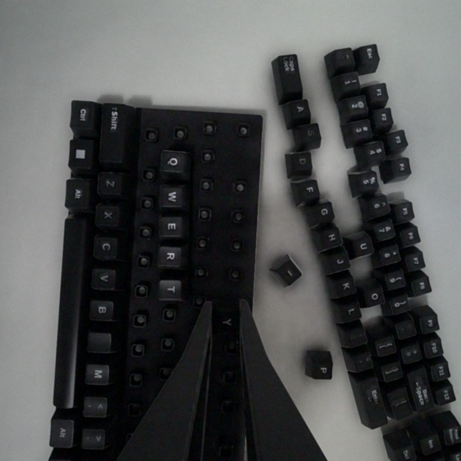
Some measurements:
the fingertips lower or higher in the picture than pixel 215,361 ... higher
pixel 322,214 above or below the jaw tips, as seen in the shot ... above
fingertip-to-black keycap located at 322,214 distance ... 3.7 inches
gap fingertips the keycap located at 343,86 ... 6.7 inches
